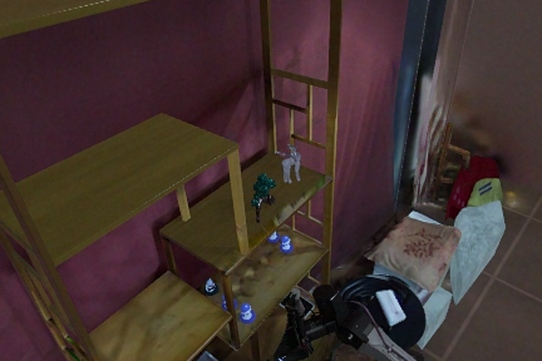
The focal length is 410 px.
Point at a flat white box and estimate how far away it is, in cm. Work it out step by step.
Pixel: (389, 303)
Edge pixels: (382, 291), (398, 322)
Span in the image = sqrt((398 - 382)**2 + (322 - 291)**2) = 35 px
Physical span ~ 13.8 cm
Depth = focal length * physical span / span in the image = 410 * 13.8 / 35 = 161.7 cm
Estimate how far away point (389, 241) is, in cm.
202.4
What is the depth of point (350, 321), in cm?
105.8
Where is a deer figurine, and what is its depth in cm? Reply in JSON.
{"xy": [286, 169], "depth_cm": 120.0}
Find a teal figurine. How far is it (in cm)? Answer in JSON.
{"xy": [262, 182], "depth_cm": 106.6}
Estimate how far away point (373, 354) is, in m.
1.029
